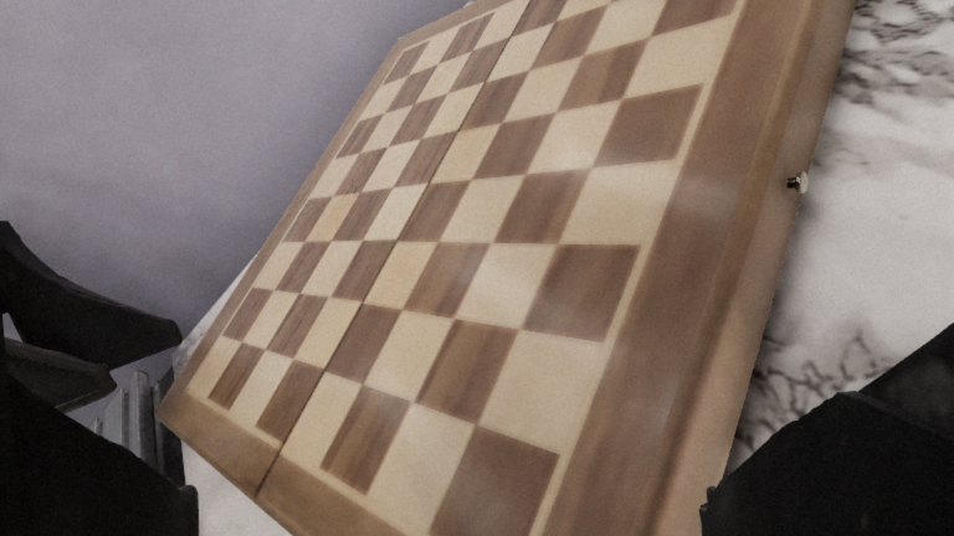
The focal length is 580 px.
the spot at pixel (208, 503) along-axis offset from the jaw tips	17cm.
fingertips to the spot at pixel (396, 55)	35cm.
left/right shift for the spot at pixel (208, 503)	12cm to the left.
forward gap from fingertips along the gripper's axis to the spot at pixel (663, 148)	9cm.
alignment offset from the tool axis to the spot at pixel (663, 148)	6cm to the right / 7cm up.
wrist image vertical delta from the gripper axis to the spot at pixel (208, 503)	9cm down.
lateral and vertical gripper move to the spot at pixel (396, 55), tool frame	5cm to the left / 15cm up.
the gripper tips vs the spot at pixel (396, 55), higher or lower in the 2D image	Lower.
